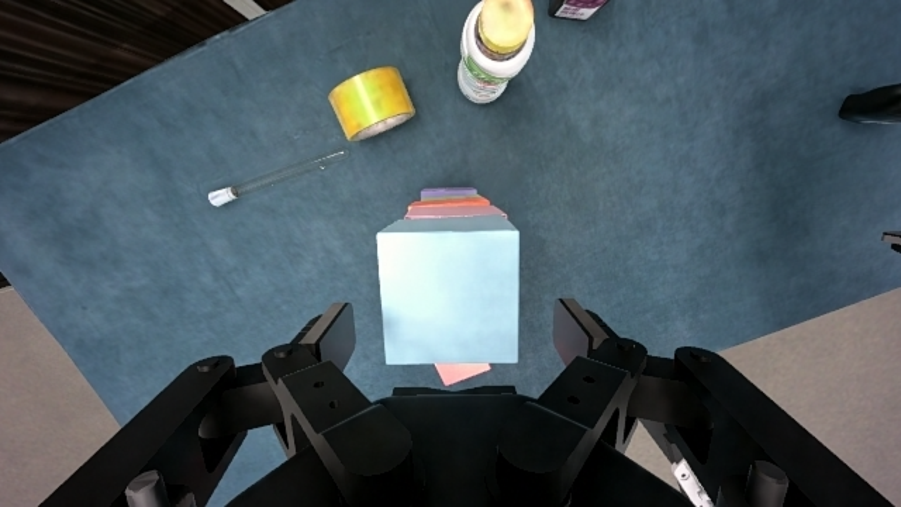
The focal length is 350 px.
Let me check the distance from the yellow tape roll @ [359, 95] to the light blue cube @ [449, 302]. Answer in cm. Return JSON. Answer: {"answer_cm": 30.5}
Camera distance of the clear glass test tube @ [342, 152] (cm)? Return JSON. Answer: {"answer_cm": 46.6}
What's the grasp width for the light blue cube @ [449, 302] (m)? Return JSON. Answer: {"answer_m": 0.068}
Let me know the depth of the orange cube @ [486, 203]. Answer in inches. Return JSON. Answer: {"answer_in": 11.7}
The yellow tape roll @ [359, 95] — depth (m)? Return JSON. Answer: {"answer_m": 0.381}
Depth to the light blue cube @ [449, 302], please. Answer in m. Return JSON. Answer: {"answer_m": 0.171}
